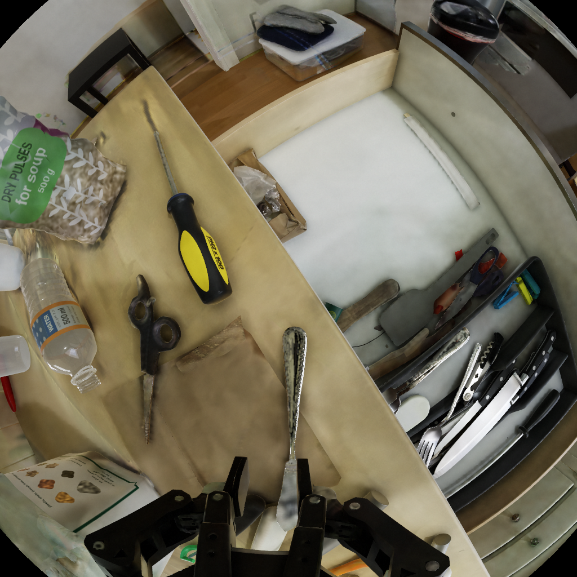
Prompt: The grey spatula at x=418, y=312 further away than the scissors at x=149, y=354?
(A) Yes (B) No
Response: A

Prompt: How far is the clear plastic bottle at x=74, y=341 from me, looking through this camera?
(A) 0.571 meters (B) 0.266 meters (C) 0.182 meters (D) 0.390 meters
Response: C

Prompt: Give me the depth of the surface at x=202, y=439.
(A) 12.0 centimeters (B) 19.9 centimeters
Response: B

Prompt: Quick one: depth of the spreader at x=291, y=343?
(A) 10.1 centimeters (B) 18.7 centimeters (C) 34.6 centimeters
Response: B

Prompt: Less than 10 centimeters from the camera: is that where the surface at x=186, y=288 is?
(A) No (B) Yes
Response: A

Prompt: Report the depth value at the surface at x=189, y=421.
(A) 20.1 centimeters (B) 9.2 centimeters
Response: A

